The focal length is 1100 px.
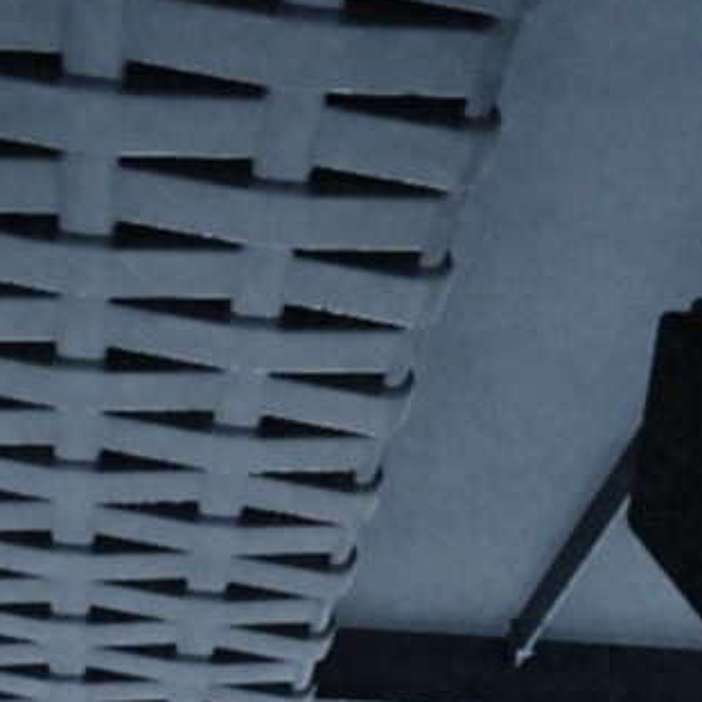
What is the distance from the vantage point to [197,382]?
4.95 inches

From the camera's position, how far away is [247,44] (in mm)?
96

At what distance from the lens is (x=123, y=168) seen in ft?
0.345

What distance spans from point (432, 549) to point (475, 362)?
0.242 ft

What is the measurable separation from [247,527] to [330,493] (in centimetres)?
1.3

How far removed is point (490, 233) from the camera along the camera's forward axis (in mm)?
204

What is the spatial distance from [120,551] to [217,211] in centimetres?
6.0

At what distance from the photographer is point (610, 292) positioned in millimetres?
218

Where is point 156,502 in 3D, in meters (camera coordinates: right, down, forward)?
(-0.026, 0.020, 0.143)

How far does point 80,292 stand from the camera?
11.3 cm

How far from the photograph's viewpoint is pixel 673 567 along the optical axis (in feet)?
0.285

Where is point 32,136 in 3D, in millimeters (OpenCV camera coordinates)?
(-30, -20, 100)

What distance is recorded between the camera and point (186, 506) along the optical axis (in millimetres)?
143

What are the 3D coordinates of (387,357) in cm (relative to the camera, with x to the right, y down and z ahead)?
(0.4, 0.1, 12.6)

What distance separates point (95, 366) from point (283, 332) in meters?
0.022

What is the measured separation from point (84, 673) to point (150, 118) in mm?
104

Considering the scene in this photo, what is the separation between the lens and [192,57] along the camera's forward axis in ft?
0.318

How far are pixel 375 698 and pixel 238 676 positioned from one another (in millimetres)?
143
